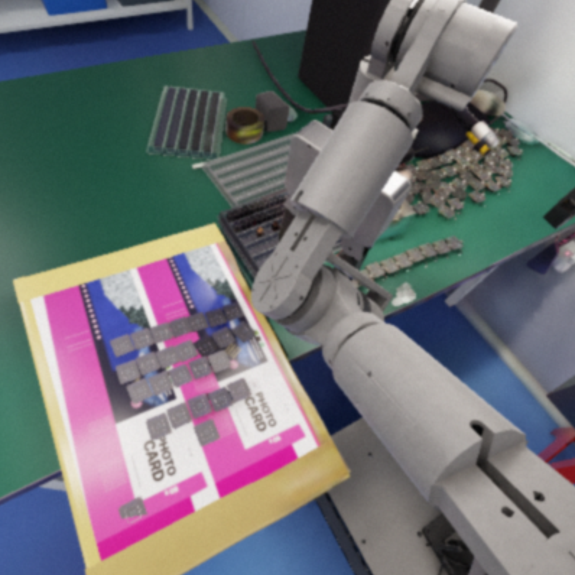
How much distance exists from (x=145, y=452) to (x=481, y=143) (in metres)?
0.966

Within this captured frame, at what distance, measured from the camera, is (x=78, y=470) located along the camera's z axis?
0.555 metres

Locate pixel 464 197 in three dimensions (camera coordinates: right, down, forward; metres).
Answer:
(0.500, -0.255, 1.133)

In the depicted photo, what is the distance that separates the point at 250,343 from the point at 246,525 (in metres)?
0.321

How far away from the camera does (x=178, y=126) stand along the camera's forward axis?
1.099 m

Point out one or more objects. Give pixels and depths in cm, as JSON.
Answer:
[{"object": "tray", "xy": [155, 150], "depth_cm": 104.8}]

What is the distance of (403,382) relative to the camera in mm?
267

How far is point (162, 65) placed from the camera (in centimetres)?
129.1

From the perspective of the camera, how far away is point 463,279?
0.989 m

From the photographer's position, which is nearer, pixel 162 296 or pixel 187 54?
pixel 162 296

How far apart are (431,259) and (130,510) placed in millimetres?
876

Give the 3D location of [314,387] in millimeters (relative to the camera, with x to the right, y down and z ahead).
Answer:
(103, 430, 1563)

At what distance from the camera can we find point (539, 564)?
187mm

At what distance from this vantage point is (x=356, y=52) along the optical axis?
1.109m

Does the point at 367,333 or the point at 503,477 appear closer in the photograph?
the point at 503,477

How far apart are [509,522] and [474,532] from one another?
19mm

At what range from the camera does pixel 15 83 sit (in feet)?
3.689
